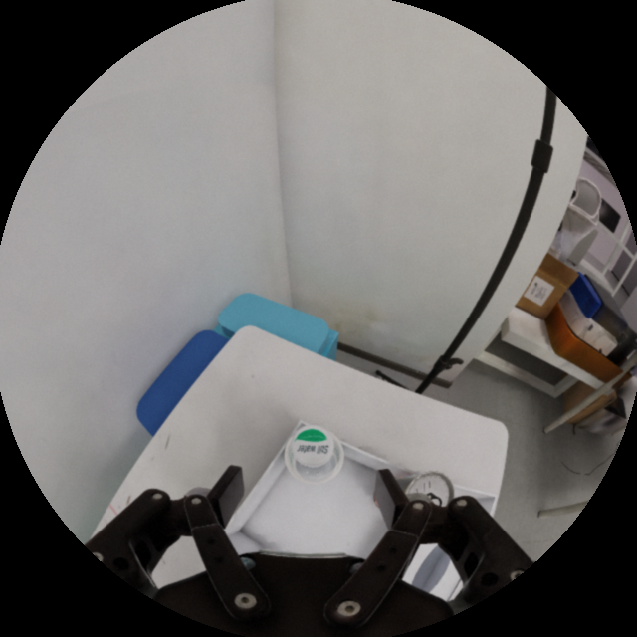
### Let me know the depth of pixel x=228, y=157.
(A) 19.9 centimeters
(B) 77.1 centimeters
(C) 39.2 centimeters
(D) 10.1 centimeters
C

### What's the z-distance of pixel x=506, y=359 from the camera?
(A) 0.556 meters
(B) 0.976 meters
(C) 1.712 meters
B

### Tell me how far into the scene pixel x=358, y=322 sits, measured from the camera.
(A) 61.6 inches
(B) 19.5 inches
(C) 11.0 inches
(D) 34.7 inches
D

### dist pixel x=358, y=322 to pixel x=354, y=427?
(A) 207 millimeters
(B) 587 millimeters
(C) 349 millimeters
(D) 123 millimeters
B

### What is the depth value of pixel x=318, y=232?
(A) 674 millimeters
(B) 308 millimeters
A

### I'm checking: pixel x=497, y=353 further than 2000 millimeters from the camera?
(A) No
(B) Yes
A

